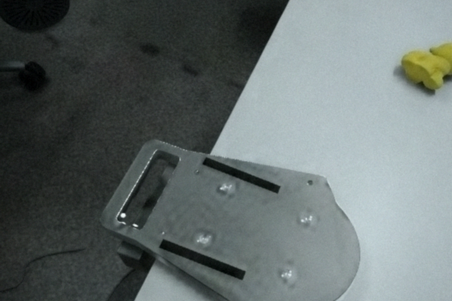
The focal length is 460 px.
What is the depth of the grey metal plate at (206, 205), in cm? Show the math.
Actual size ≈ 27.9 cm
Edges: (125, 174), (352, 280)
Size in the image = √((352 - 125)² + (280 - 174)²) = 251 px
Distance from the camera = focal length · actual size / size in the image = 460 · 27.9 / 251 = 51.1 cm
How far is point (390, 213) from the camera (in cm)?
55.8
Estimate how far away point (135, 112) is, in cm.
134.0
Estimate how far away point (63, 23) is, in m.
1.466
